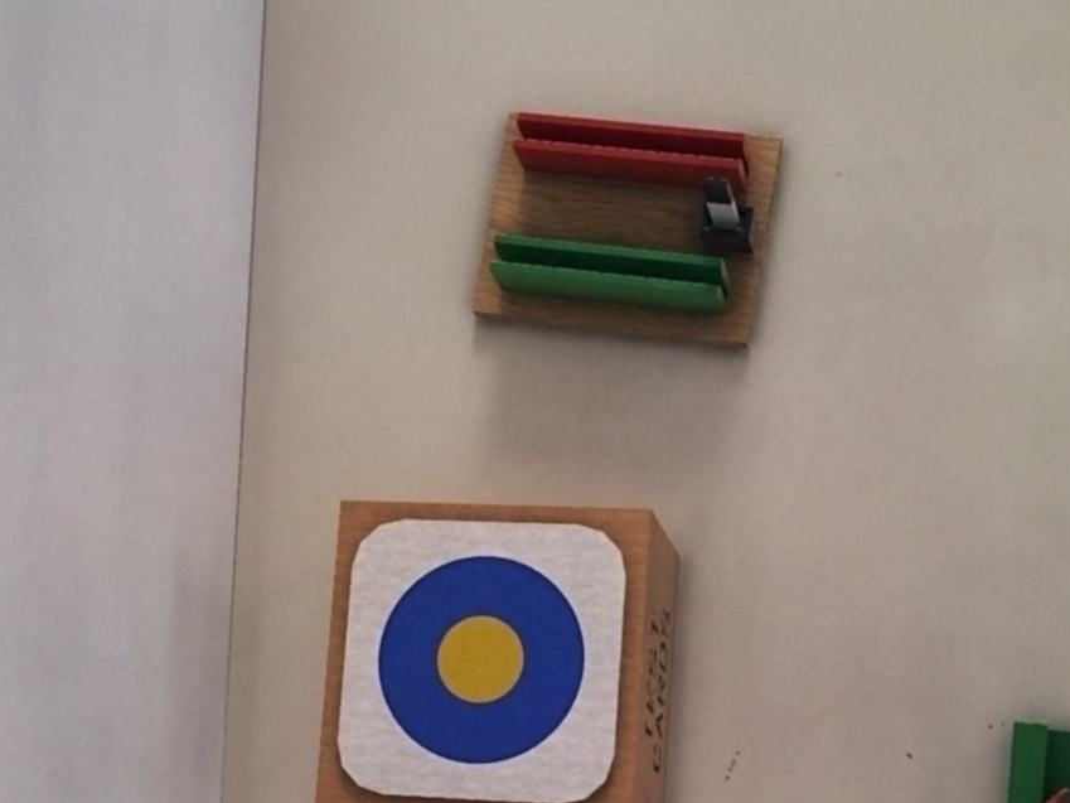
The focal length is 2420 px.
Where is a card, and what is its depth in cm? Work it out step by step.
Location: (485, 670)
Edges: (473, 799), (490, 522)
Span in pixels = sqrt((490 - 473)**2 + (799 - 522)**2) = 278 px
True span ~ 12.2 cm
Depth = focal length * true span / span in pixels = 2420 * 12.2 / 278 = 106.2 cm
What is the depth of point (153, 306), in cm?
108.7
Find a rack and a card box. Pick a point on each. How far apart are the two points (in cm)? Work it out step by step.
Rack: at (611, 206), depth ~ 118.1 cm
Card box: at (647, 710), depth ~ 106.3 cm
Gap in the image plane ~ 24.1 cm
Depth gap = 118.1 - 106.3 = 11.8 cm
Total distance = sqrt(gap in the image plane**2 + depth gap**2) = sqrt(24.1**2 + 11.8**2) = 26.8 cm
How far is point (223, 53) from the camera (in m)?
1.189
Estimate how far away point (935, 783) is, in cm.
110.5
